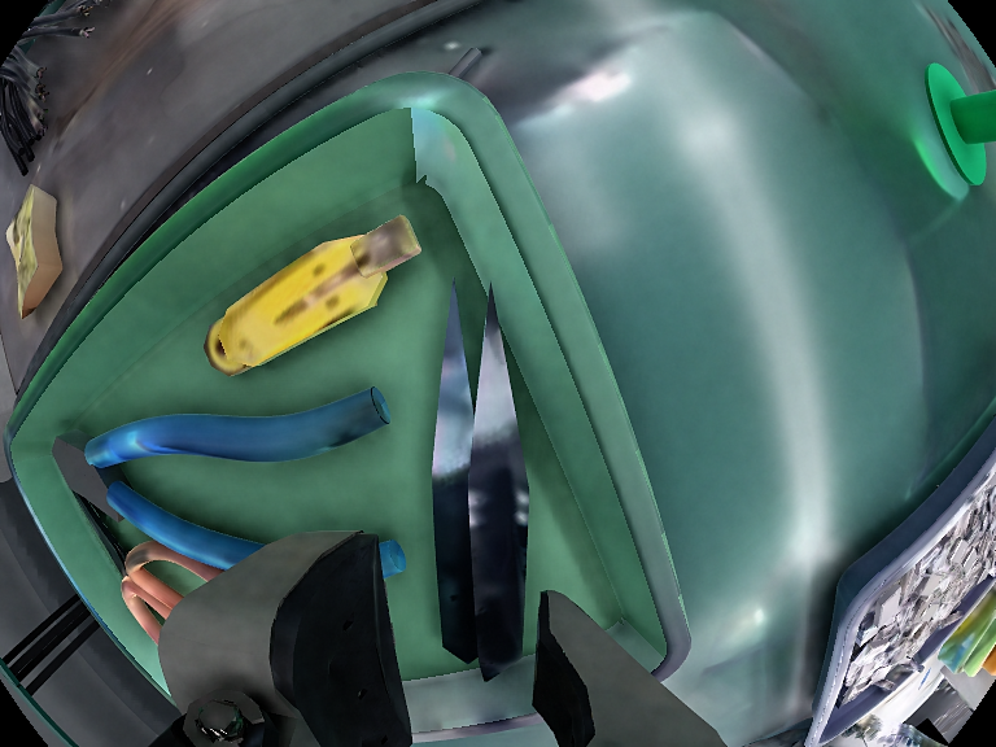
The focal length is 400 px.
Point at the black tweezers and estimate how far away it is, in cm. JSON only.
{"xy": [481, 604], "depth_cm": 9.1}
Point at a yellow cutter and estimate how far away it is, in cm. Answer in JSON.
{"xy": [336, 271], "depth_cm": 7.3}
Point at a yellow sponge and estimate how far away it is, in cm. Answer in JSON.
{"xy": [55, 271], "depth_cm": 7.4}
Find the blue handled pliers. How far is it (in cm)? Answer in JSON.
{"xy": [84, 463], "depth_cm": 8.2}
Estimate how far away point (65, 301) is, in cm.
8.2
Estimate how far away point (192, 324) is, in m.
0.086
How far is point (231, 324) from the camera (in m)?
0.076
